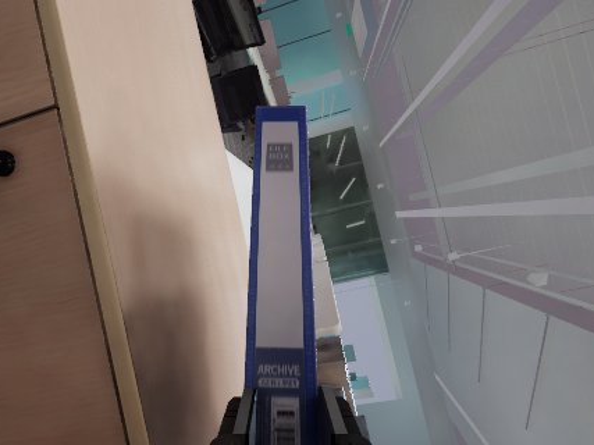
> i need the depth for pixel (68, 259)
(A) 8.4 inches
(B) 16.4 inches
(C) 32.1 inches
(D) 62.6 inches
A
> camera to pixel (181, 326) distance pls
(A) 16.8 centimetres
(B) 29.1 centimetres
B
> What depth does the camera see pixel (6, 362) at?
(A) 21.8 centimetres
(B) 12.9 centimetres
A
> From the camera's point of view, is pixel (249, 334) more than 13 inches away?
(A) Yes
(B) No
B
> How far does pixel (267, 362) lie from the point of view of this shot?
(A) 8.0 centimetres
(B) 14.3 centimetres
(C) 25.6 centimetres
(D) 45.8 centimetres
B
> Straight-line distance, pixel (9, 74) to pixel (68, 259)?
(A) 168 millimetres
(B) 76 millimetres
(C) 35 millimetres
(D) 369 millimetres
A
